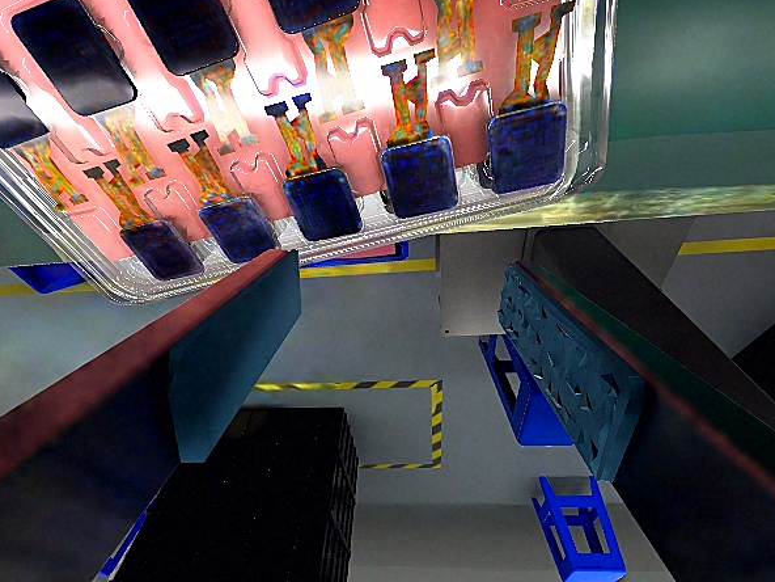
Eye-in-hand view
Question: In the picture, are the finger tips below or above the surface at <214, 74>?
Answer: In the picture, the finger tips are below the surface at <214, 74>.

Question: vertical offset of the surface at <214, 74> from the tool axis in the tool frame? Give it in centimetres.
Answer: Move the gripper 7.0 centimeters up.

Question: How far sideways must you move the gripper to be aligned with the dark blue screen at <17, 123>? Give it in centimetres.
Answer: About 17.9 centimeters to the left, I think.

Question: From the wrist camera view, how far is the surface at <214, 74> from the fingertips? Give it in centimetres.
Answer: Approximately 12.5 centimeters.

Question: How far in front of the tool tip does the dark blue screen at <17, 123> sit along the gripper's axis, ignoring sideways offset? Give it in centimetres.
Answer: That'd be 7.0 centimeters.

